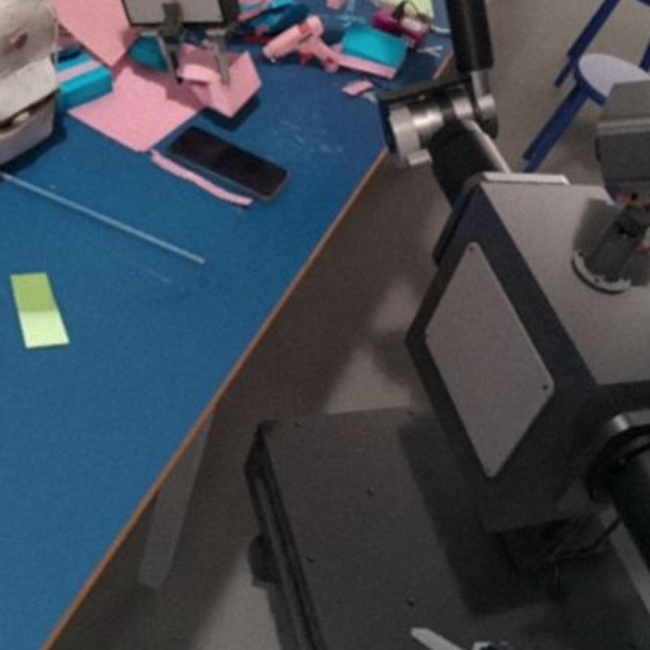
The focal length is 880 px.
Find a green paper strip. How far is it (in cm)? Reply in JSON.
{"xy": [37, 326], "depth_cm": 95.9}
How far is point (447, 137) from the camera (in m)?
1.186
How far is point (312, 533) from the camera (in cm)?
130.8
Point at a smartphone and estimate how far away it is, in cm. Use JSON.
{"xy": [189, 146], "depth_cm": 123.9}
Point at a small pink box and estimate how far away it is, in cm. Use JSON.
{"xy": [248, 80], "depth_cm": 131.2}
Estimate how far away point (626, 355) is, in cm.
88.8
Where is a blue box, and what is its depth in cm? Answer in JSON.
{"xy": [357, 48], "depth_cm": 153.4}
